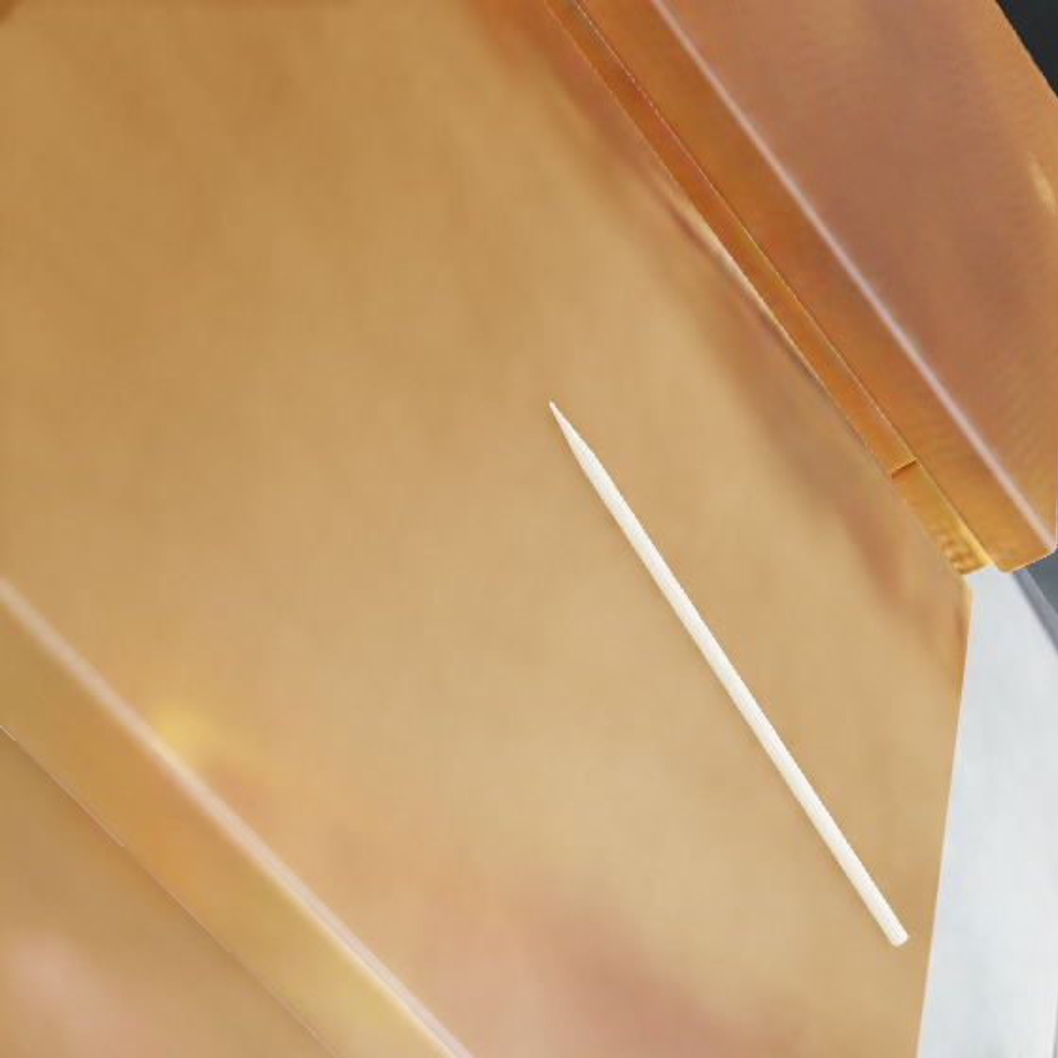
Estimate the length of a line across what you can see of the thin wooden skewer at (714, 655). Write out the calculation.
True size ≈ 14.9 cm
Edge pixels: (549, 402), (901, 942)
Size in pixels = √((901 − 549)² + (942 − 402)²) = 645 px
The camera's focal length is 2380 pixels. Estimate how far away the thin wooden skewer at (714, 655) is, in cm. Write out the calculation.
Depth = focal length × true size / size in pixels = 2380 × 14.9 / 645 = 55.0 cm
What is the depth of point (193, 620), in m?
0.388
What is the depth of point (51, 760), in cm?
37.3
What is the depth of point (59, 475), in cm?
37.3
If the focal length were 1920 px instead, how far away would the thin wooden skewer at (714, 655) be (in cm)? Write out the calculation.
Depth = focal length × true size / size in pixels = 1920 × 14.9 / 645 = 44.4 cm
